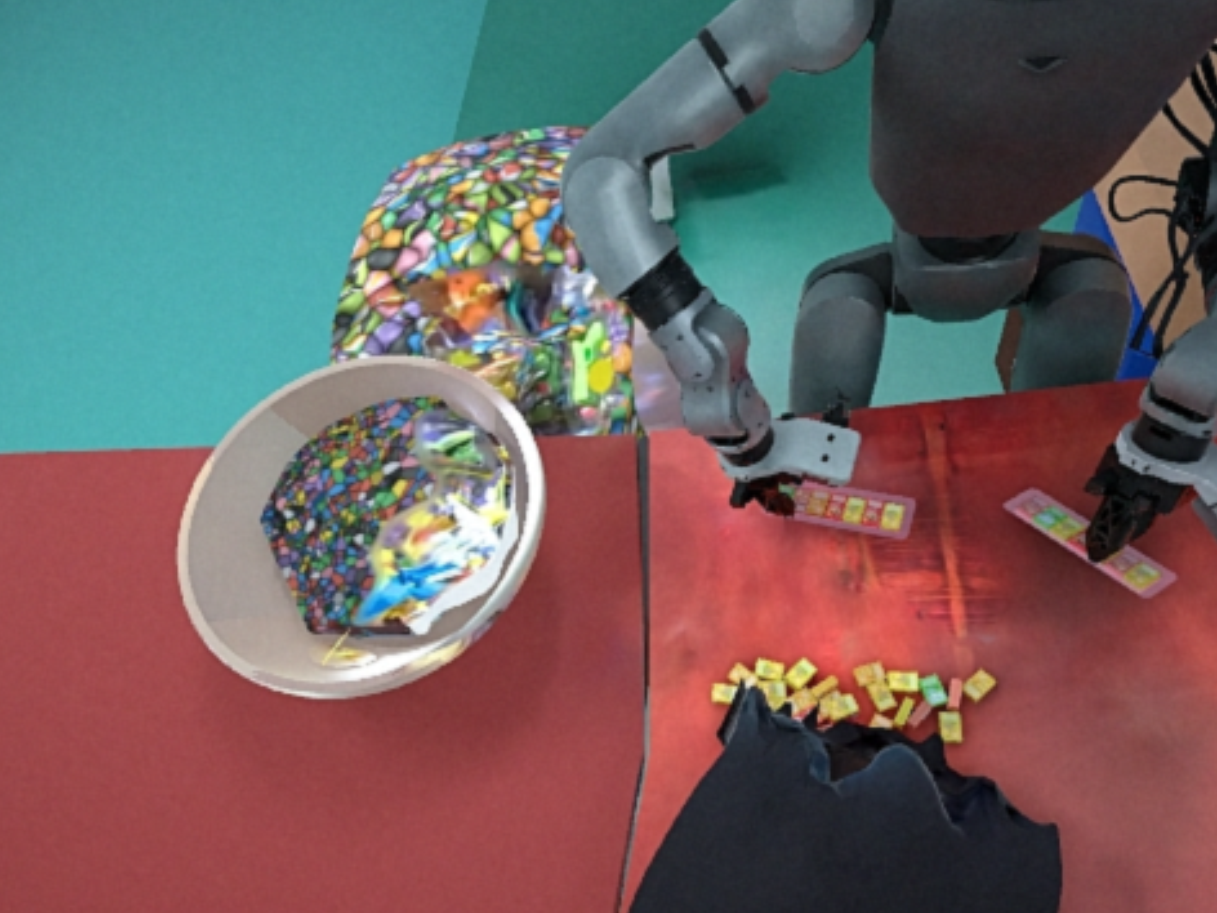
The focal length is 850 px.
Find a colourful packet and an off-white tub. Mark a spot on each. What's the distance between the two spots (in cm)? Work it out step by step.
Colourful packet: pixel (382, 566), depth ≈ 89.5 cm
Off-white tub: pixel (212, 579), depth ≈ 91.9 cm
Offset across the image ≈ 18.9 cm
Depth offset = 91.9 - 89.5 = 2.4 cm
Total distance = sqrt(offset across the image^2 + depth offset^2) = sqrt(18.9^2 + 2.4^2) = 19.1 cm
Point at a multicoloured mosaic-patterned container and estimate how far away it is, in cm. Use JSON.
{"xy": [504, 210], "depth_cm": 133.5}
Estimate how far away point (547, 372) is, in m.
1.23
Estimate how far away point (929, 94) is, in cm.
58.5
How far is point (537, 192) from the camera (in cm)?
135.3
